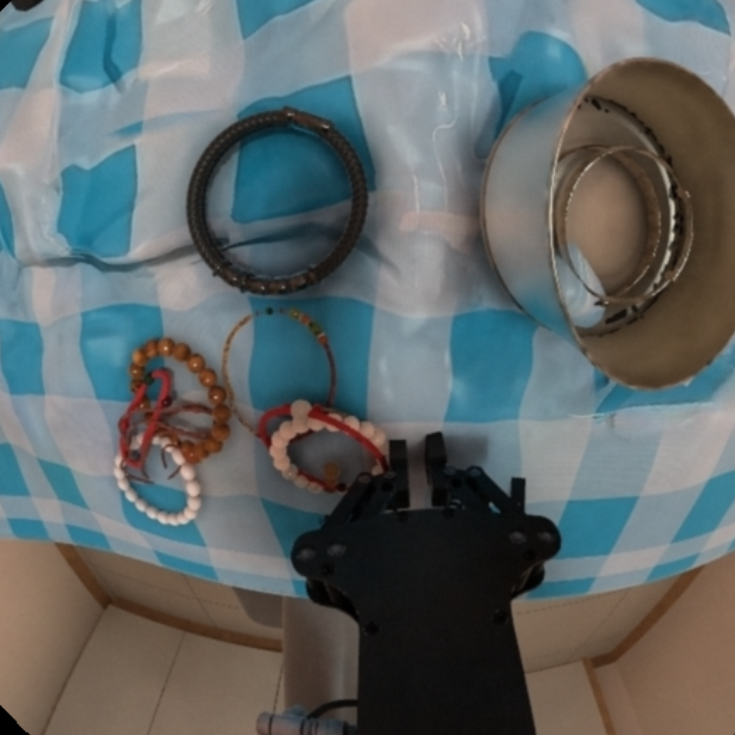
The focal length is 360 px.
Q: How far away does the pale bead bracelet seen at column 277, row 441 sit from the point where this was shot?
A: The depth is 153mm.
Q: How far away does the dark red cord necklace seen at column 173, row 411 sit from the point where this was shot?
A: The depth is 170mm.
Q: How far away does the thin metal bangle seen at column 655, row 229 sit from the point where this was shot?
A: The depth is 104mm.
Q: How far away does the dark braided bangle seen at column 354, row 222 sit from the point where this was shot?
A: The depth is 127mm.
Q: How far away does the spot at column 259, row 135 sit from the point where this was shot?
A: The depth is 129mm.
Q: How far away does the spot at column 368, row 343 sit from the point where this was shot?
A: The depth is 149mm.
